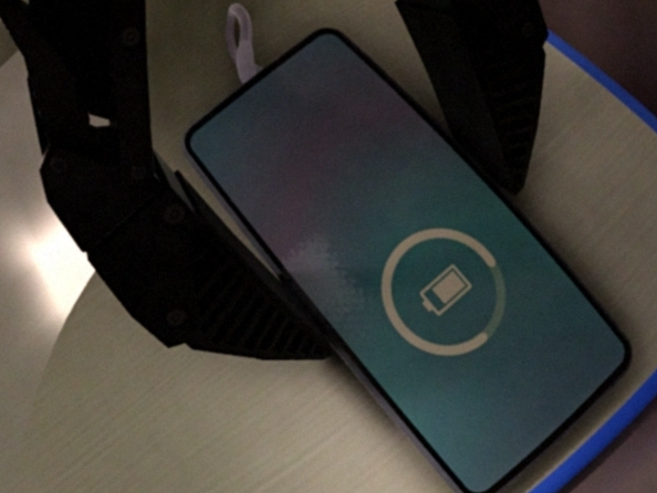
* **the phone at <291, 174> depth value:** 6.5 inches.
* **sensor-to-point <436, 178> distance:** 6.3 inches.
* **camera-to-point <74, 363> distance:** 7.4 inches.
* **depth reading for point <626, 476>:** 4.8 inches.
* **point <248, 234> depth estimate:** 6.4 inches.
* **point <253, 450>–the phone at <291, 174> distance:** 3.7 inches.
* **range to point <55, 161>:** 3.4 inches.
